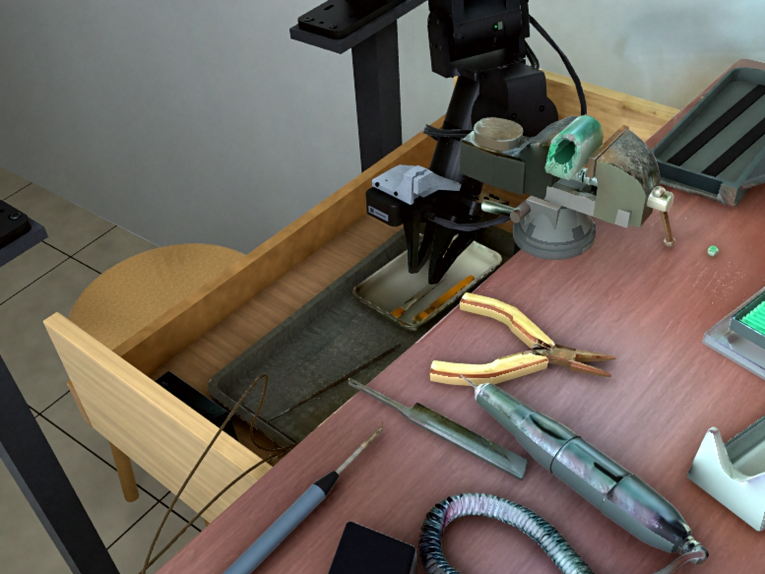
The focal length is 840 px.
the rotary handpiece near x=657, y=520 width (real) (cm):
3
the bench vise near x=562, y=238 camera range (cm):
67
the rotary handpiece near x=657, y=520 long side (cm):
17
